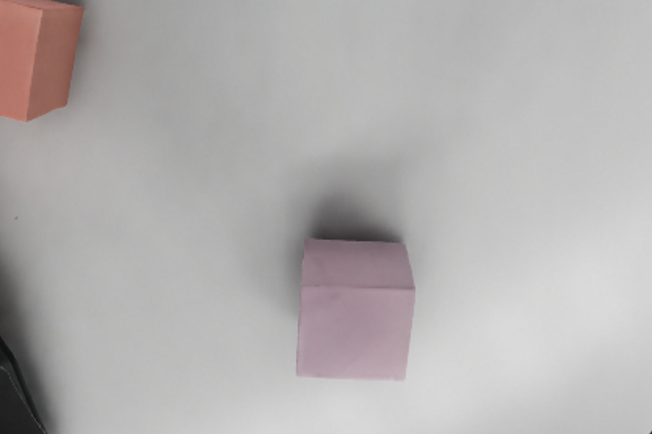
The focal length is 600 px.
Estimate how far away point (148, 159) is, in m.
0.197
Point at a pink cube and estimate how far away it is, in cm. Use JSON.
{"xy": [353, 276], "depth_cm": 17.8}
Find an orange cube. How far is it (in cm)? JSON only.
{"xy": [5, 55], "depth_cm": 15.5}
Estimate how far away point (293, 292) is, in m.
0.210
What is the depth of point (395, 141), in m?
0.195
